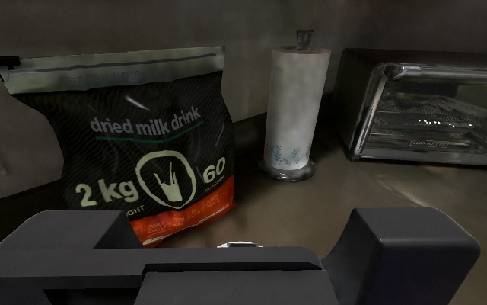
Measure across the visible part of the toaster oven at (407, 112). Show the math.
True size ≈ 33.4 cm
Edges: (407, 160), (409, 50)
Size in pixels = sqrt((409 - 407)^2 + (160 - 50)^2) = 110 px
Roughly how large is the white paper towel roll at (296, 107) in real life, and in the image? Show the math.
True size ≈ 28.0 cm
Edges: (291, 169), (301, 51)
Size in pixels = sqrt((301 - 291)^2 + (169 - 51)^2) = 118 px
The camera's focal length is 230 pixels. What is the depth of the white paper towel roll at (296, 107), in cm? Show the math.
Distance = focal length * true size / size in pixels = 230 * 28.0 / 118 = 54.6 cm
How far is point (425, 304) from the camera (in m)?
0.050
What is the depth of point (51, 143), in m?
0.395
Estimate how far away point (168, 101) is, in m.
0.343
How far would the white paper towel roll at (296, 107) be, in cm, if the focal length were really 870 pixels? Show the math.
Distance = focal length * true size / size in pixels = 870 * 28.0 / 118 = 206.4 cm
